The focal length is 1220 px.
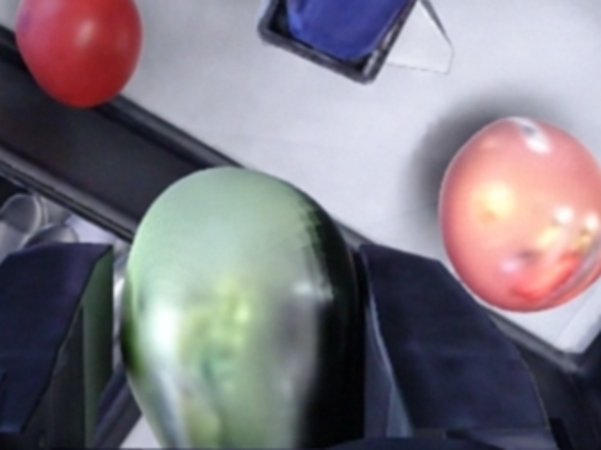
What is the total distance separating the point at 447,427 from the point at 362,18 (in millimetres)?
121

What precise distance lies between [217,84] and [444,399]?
17.9 cm

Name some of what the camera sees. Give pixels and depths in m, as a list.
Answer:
- red toy apple [55, 22]: 0.262 m
- red toy tomato [511, 181]: 0.277 m
- green toy vegetable [247, 309]: 0.153 m

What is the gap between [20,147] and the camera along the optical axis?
0.265 m

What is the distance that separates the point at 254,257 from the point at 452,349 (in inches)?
1.07

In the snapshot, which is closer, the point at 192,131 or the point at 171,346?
the point at 171,346

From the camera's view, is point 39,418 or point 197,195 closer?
point 39,418

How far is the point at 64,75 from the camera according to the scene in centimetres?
26.8

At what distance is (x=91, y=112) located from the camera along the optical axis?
0.299 m

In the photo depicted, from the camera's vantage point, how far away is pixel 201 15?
0.294 metres

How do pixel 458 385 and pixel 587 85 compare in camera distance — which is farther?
pixel 587 85

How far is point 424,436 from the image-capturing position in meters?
0.131

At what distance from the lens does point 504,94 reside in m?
0.305

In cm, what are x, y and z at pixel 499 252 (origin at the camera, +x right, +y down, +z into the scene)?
(4.5, 0.6, 27.9)

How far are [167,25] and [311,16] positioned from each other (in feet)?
0.221

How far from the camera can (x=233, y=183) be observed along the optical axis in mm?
161

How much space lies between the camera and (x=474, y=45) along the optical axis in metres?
0.299

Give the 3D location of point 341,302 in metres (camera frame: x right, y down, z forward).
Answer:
(0.005, 0.010, 0.155)
